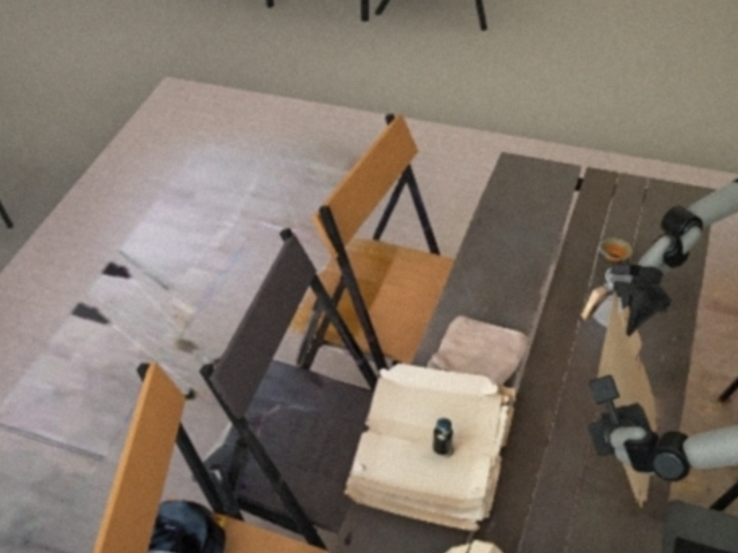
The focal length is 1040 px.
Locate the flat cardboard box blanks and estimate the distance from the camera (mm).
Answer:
(410, 408), 2249 mm

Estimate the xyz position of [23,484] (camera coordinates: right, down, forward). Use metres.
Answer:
(-0.977, 0.588, 2.909)

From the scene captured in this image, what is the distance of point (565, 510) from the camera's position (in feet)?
6.842

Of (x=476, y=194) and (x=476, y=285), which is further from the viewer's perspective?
(x=476, y=194)

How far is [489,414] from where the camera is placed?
7.307ft

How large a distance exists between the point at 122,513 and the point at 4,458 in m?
1.271

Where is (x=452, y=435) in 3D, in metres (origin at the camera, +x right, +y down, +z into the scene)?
(0.170, 0.325, 2.131)

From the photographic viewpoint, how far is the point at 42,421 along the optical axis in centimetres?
308.2

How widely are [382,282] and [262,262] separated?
31.69 inches

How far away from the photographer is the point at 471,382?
228.6cm

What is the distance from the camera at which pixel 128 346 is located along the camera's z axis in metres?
3.319

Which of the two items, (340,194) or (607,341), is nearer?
(607,341)

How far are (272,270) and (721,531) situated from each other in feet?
4.242

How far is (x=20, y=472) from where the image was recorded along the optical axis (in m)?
2.938

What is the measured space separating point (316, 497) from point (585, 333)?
733mm

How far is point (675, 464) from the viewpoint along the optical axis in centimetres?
166.8

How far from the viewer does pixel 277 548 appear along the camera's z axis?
2.283 meters

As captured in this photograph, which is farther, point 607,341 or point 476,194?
point 476,194

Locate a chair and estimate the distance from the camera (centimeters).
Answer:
[262,463], 224.5 centimeters
